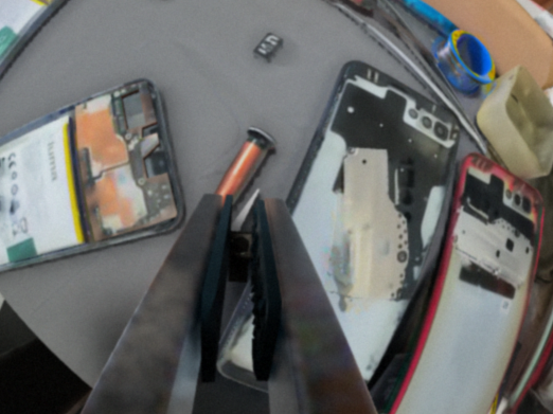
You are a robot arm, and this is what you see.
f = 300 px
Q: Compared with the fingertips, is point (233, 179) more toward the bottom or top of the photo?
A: Top
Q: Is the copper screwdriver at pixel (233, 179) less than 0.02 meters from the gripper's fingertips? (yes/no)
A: No
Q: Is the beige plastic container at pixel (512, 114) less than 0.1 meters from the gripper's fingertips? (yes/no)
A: No
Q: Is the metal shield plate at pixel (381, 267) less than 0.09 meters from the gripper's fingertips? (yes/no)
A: Yes
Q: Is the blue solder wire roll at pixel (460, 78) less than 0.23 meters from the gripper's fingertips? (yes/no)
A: Yes
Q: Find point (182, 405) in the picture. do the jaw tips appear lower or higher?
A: Higher
